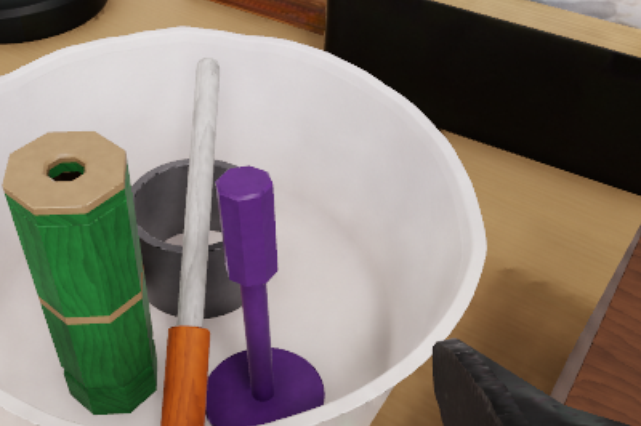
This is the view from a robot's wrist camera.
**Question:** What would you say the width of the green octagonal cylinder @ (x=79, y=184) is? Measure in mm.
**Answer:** 39 mm

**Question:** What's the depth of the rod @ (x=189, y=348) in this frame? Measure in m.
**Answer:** 0.292 m

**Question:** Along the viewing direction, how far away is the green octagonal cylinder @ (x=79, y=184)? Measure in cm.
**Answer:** 23.0 cm

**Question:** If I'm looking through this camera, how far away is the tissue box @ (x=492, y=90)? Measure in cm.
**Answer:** 42.7 cm

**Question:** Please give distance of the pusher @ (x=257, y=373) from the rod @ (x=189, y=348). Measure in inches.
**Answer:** 1.2 in

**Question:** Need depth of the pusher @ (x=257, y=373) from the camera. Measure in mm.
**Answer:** 299 mm

